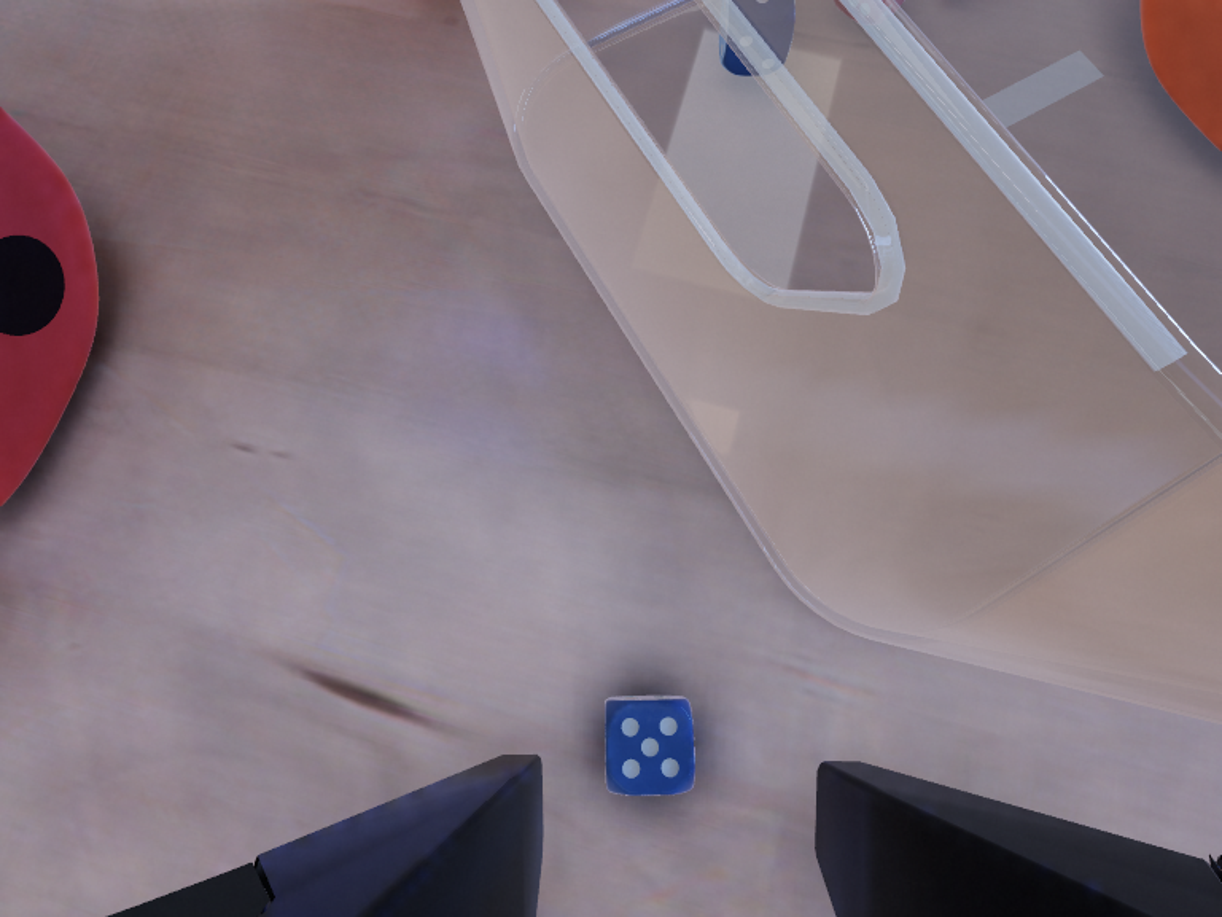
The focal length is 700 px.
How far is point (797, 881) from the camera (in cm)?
11.6
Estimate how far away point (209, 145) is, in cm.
15.5
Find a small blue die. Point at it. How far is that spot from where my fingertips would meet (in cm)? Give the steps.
Where the fingertips would meet: pixel (677, 791), depth ≈ 7.2 cm
Small blue die: pixel (662, 731), depth ≈ 10.9 cm
Forward = object depth - fingertip depth = 10.9 - 7.2 = 3.7 cm
Right of the fingertips ≈ 0.1 cm
Down from the fingertips ≈ 0.8 cm
Distance = √(forward² + right² + down²) = √(3.7² + 0.1² + 0.8²) = 3.8 cm
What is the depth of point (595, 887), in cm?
11.6
